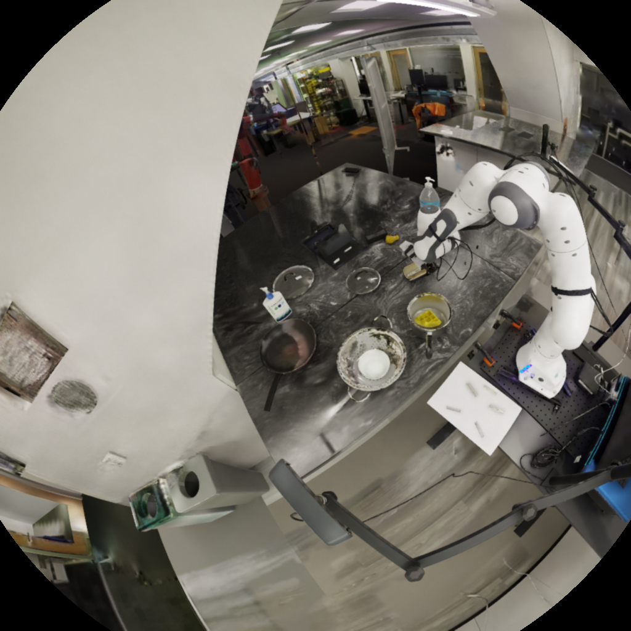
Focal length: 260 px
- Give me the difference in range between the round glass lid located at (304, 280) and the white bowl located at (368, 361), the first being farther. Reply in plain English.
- That's about 14.3 in.
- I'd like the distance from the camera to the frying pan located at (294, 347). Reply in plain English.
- It's 44.6 in away.
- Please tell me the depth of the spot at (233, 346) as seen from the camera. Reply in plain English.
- The spot at (233, 346) sits about 49.5 in away.
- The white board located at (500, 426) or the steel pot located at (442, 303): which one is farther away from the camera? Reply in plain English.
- That's the steel pot.
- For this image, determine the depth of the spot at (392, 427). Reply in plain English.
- Depth: 68.7 in.
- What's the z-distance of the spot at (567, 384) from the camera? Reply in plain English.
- Looks like 23.1 in.
